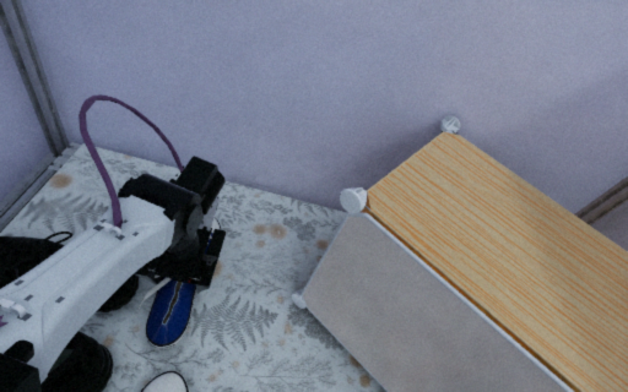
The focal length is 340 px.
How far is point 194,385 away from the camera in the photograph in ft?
1.77

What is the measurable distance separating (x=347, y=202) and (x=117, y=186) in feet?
1.80

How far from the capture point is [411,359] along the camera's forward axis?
0.51m

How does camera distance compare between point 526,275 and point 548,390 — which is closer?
point 548,390

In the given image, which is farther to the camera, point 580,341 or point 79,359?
point 79,359

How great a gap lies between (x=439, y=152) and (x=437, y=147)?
0.040ft

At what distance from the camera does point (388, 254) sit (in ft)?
1.43

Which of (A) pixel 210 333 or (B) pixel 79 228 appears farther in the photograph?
(B) pixel 79 228

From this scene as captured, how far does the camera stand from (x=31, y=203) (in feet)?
2.15

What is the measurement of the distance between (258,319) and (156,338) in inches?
7.05

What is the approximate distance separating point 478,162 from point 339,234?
29.4 centimetres

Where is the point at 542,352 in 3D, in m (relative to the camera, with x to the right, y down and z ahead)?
(0.252, 0.172, 0.374)

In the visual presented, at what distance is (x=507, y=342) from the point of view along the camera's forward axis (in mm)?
374

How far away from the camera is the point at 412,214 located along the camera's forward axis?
45.9 cm

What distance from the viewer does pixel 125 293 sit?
56.2 centimetres

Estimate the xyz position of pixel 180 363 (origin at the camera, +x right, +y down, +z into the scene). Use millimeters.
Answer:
(-217, 273, 554)

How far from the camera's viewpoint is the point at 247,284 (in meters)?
0.67
